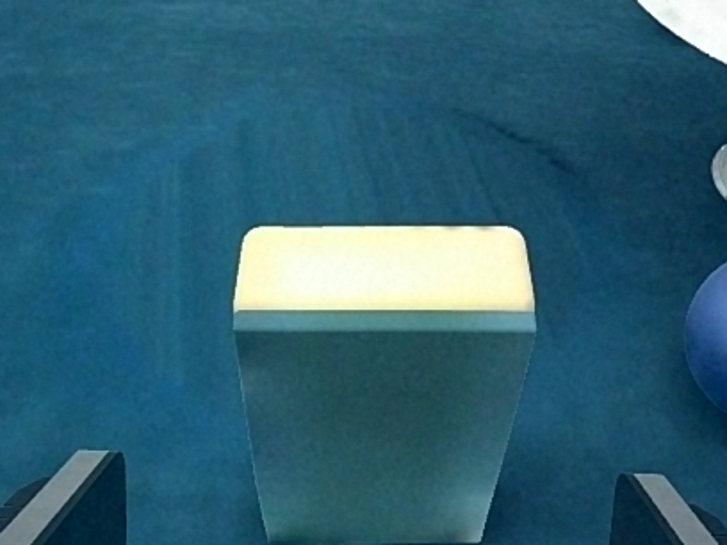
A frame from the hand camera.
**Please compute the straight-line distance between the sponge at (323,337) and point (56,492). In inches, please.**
Around 2.8 in

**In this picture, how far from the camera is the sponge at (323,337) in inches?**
Around 7.2 in

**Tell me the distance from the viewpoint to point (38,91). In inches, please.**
Around 17.2 in

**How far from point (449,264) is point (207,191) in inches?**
Around 8.3 in

